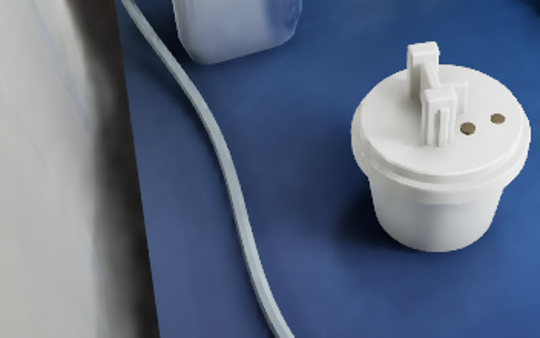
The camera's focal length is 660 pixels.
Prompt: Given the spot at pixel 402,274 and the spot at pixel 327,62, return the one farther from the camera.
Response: The spot at pixel 327,62 is further.

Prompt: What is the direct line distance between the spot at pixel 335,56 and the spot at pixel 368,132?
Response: Approximately 98 mm.

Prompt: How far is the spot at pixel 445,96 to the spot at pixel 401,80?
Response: About 33 mm apart.

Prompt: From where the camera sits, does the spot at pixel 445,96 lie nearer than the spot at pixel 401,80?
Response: yes

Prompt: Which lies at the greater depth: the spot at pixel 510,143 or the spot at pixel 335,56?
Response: The spot at pixel 335,56 is farther.

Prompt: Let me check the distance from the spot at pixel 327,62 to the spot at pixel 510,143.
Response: They're about 113 mm apart.

